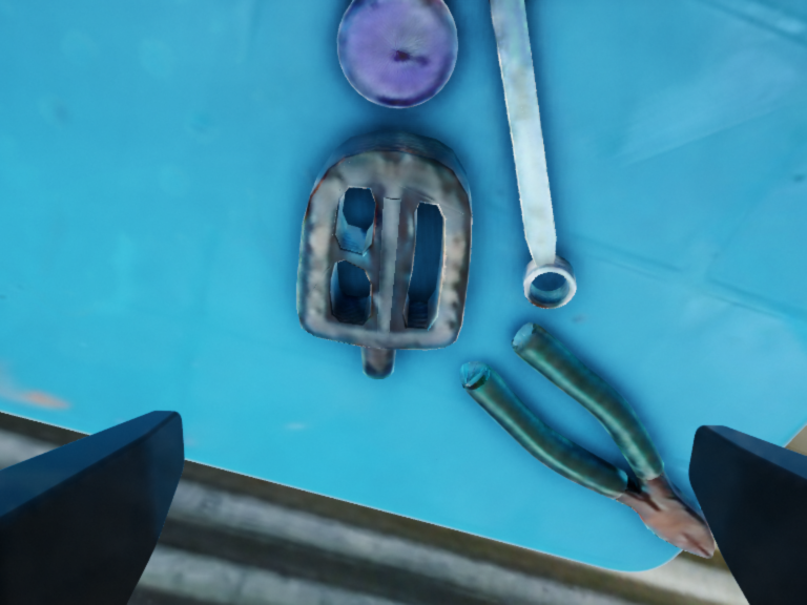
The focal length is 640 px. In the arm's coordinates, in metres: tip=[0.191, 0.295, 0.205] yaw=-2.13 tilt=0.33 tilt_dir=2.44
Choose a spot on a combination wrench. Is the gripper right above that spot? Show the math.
Combination wrench: pixel (523, 104)
Spot straight below the gripper: (441, 137)
Offset right in the image ≈ 0.026 m
Offset up in the image ≈ 0.015 m
Image right, in the arm's axes = (cos(yaw), sin(yaw)) = (cos(-2.13), sin(-2.13)) = (-0.531, -0.848)
Image up, in the arm's axes = (-sin(yaw), cos(yaw)) = (0.848, -0.531)
Move = offset right × image right + offset up × image up = 0.026 × (-0.531, -0.848) + 0.015 × (0.848, -0.531) = (-0.001, -0.030) m
New position = tip + move = (0.191, 0.295) + (-0.001, -0.030) = (0.190, 0.265) m
Distance to move = √((-0.001)² + (-0.030)²) = 0.030 m
Lined up (within 0.02 m)? 0.030 ≥ 0.02, so no
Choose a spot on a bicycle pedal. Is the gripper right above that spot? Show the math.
Bicycle pedal: pixel (372, 327)
Spot straight below the gripper: (441, 137)
Offset right in the image ≈ -0.022 m
Offset up in the image ≈ -0.072 m
Image right, in the arm's axes = (cos(yaw), sin(yaw)) = (cos(-2.13), sin(-2.13)) = (-0.531, -0.848)
Image up, in the arm's axes = (-sin(yaw), cos(yaw)) = (0.848, -0.531)
Move = offset right × image right + offset up × image up = -0.022 × (-0.531, -0.848) + (-0.072) × (0.848, -0.531) = (-0.049, 0.057) m
New position = tip + move = (0.191, 0.295) + (-0.049, 0.057) = (0.142, 0.352) m
Distance to move = √((-0.049)² + 0.057²) = 0.075 m
Lined up (within 0.02 m)? 0.075 ≥ 0.02, so no
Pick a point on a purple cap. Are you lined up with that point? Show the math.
Purple cap: pixel (385, 60)
Spot straight below the gripper: (441, 137)
Offset right in the image ≈ -0.020 m
Offset up in the image ≈ 0.028 m
Image right, in the arm's axes = (cos(yaw), sin(yaw)) = (cos(-2.13), sin(-2.13)) = (-0.531, -0.848)
Image up, in the arm's axes = (-sin(yaw), cos(yaw)) = (0.848, -0.531)
Move = offset right × image right + offset up × image up = -0.020 × (-0.531, -0.848) + 0.028 × (0.848, -0.531) = (0.034, 0.002) m
New position = tip + move = (0.191, 0.295) + (0.034, 0.002) = (0.225, 0.297) m
Distance to move = √(0.034² + 0.002²) = 0.034 m
Lined up (within 0.02 m)? 0.034 ≥ 0.02, so no
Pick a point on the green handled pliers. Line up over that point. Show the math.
Green handled pliers: pixel (646, 496)
Spot straight below the gripper: (441, 137)
Offset right in the image ≈ 0.112 m
Offset up in the image ≈ -0.174 m
Image right, in the arm's axes = (cos(yaw), sin(yaw)) = (cos(-2.13), sin(-2.13)) = (-0.531, -0.848)
Image up, in the arm's axes = (-sin(yaw), cos(yaw)) = (0.848, -0.531)
Move = offset right × image right + offset up × image up = 0.112 × (-0.531, -0.848) + (-0.174) × (0.848, -0.531) = (-0.207, -0.003) m
New position = tip + move = (0.191, 0.295) + (-0.207, -0.003) = (-0.016, 0.292) m
Distance to move = √((-0.207)² + (-0.003)²) = 0.207 m
Lined up before moving (within 0.02 m)? 0.207 ≥ 0.02, so no
